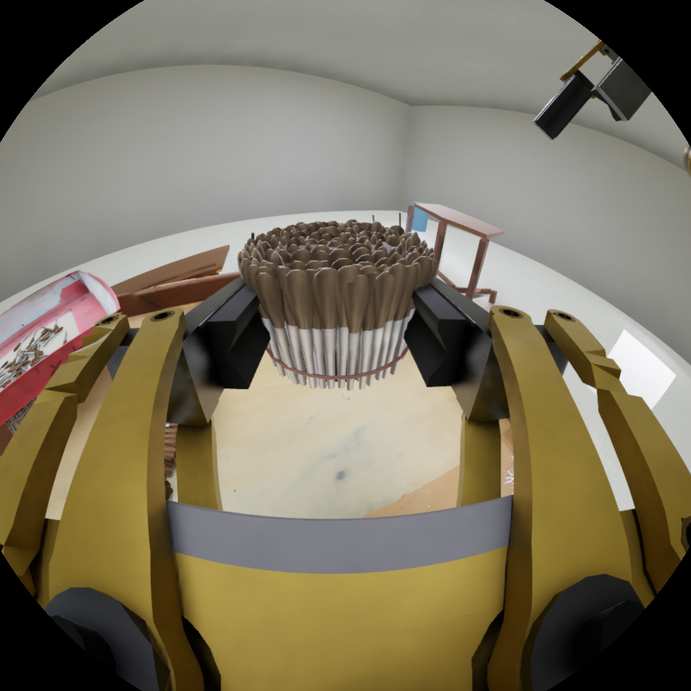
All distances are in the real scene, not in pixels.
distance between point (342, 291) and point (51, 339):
0.435 m
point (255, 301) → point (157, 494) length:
0.067 m
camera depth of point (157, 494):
0.018 m
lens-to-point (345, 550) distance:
0.018 m
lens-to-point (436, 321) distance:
0.065 m
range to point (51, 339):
0.225 m
